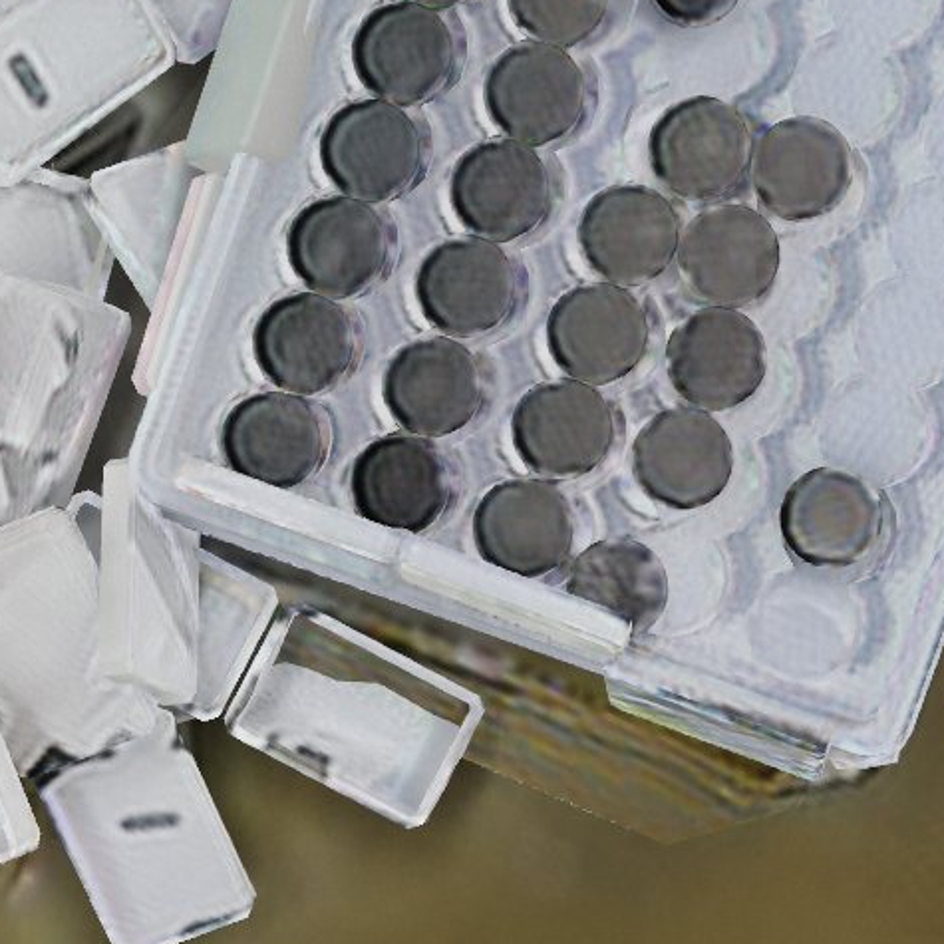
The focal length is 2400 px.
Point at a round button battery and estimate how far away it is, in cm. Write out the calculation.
Pixel: (827, 507)
Edges: (794, 554), (867, 481)
Size in the image = √((867 − 794)² + (554 − 481)²) = 103 px
Physical size ≈ 1.2 cm
Depth = focal length × physical size / size in the image = 2400 × 1.2 / 103 = 28.0 cm
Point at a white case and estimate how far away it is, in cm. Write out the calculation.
Pixel: (412, 758)
Edges: (253, 661), (454, 768)
Size in the image = √((454 − 253)² + (768 − 661)²) = 228 px
Physical size ≈ 2.7 cm
Depth = focal length × physical size / size in the image = 2400 × 2.7 / 228 = 28.4 cm
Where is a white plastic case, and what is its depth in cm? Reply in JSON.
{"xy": [30, 587], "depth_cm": 26.8}
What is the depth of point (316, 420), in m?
0.28
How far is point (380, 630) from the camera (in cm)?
29.2
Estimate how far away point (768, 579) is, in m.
0.27
